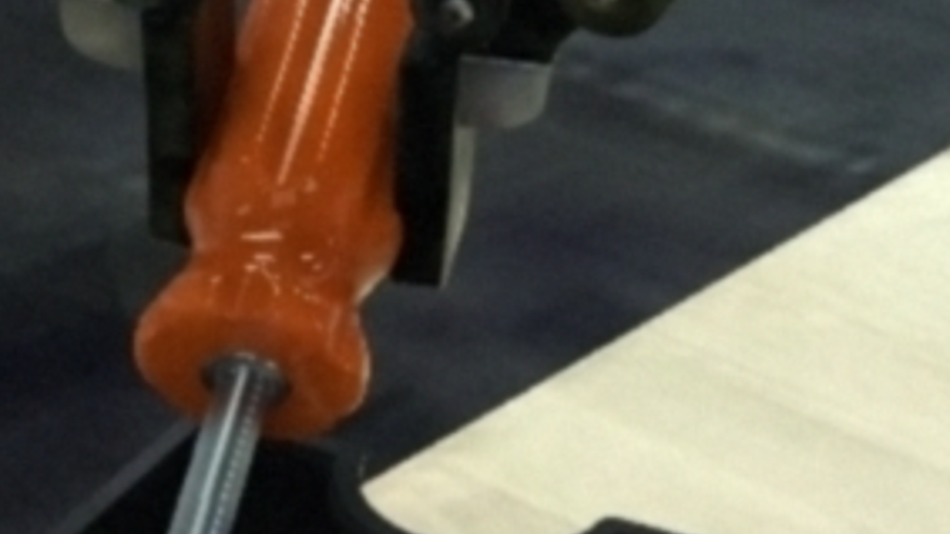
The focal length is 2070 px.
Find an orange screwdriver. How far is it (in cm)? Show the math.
Position in the image: (323, 159)
Endpoints: (137, 332), (355, 408)
Size in pixels = √((355 - 137)² + (408 - 332)²) = 231 px
Physical size ≈ 2.9 cm
Distance = focal length × physical size / size in pixels = 2070 × 2.9 / 231 = 26.0 cm
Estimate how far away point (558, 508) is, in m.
0.417
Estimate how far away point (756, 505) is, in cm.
42.8
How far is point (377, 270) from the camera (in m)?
0.277
